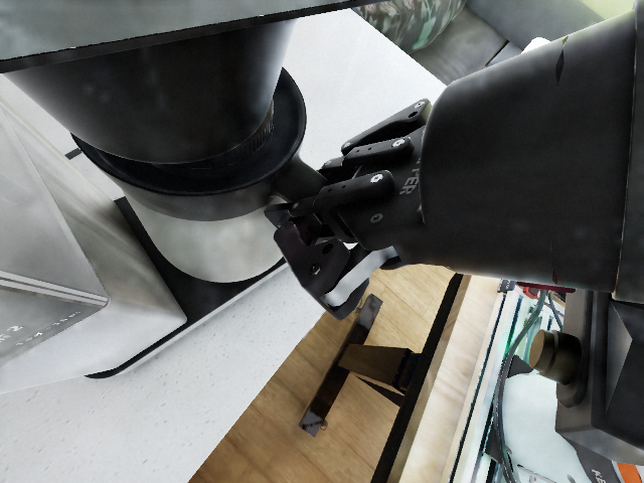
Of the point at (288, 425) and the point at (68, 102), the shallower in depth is the point at (68, 102).
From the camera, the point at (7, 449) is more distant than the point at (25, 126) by 63 millimeters.
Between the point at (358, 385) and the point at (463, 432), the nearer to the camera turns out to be the point at (463, 432).
